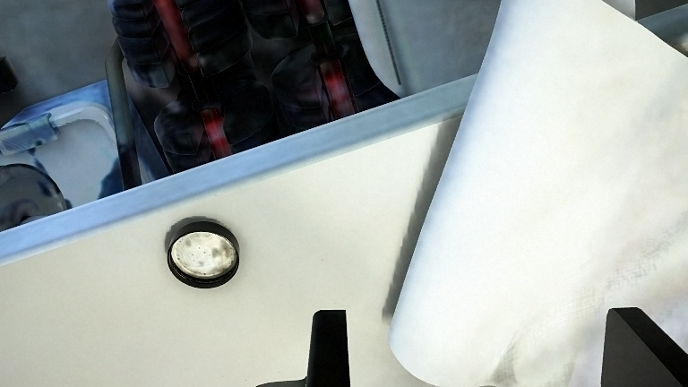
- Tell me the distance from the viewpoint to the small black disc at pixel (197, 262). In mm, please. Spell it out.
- five hundred forty-three millimetres
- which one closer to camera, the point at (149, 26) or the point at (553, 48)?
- the point at (553, 48)
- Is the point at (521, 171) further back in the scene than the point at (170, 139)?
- no
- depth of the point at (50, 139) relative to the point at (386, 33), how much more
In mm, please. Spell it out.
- four hundred forty-one millimetres
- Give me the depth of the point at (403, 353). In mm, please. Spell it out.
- five hundred fifty-two millimetres
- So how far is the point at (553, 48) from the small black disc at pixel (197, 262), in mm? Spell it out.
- two hundred eighty-three millimetres
